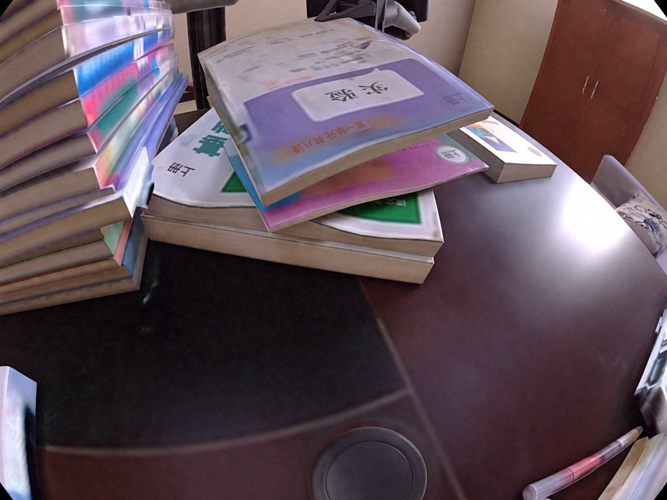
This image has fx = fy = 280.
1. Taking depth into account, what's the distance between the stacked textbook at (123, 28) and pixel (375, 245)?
21.5 centimeters.
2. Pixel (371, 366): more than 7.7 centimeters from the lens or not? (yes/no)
Yes.
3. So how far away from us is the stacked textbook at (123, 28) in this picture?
9.8 centimeters.
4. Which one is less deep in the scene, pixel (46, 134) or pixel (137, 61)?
Pixel (46, 134).
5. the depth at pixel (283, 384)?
13.2 centimeters.
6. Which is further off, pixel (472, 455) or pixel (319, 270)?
Pixel (319, 270).
